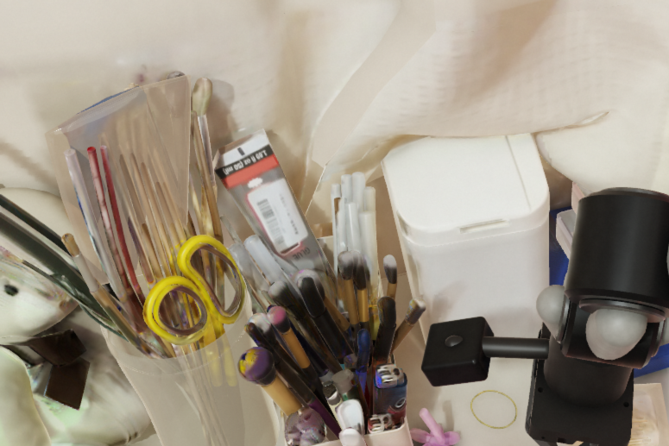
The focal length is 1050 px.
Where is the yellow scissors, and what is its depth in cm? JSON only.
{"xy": [192, 285], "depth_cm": 72.9}
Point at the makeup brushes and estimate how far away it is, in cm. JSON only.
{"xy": [337, 330], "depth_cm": 79.5}
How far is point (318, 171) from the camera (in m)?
0.866
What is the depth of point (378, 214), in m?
0.941
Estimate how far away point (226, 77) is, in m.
0.747
